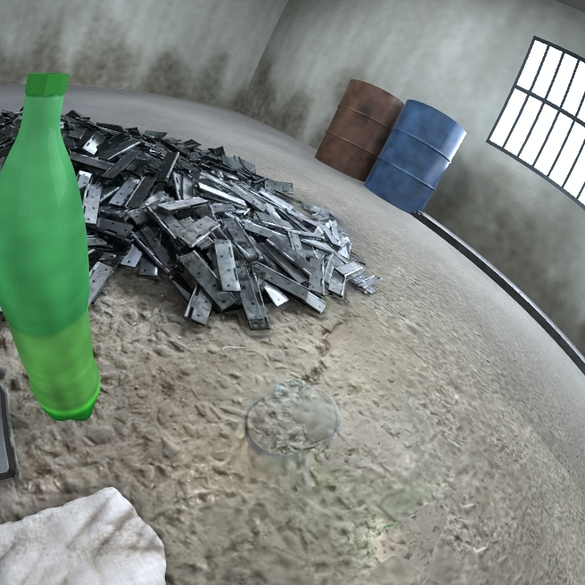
is the hinge @ (x=193, y=229) behind the green bottle @ (x=25, y=259) depth-wise
Options: No | Yes
Yes
Tell me how far into the scene point (x=163, y=438) sits, measured from the camera.
Options: 10.7 in | 19.8 in
10.7 in
What's the depth of point (x=103, y=148) in this frame?
Options: 32.9 in | 21.8 in
21.8 in
Tell me the distance from the camera to point (x=220, y=542).
Options: 8.1 in | 14.5 in | 2.5 in | 4.5 in
8.1 in
What is the distance between the camera and point (x=342, y=252)?
Options: 22.0 in | 52.7 in | 81.4 in | 34.1 in
34.1 in
how far the green bottle @ (x=25, y=259) from the hinge @ (x=193, y=229)
Options: 16.5 in | 30.1 in
16.5 in
closer one? point (x=462, y=345) / point (x=24, y=465)
Options: point (x=24, y=465) | point (x=462, y=345)
point (x=24, y=465)
How much distance lies between point (x=24, y=465) and point (x=103, y=148), point to point?
Options: 17.0 in | 26.8 in | 42.2 in
26.8 in
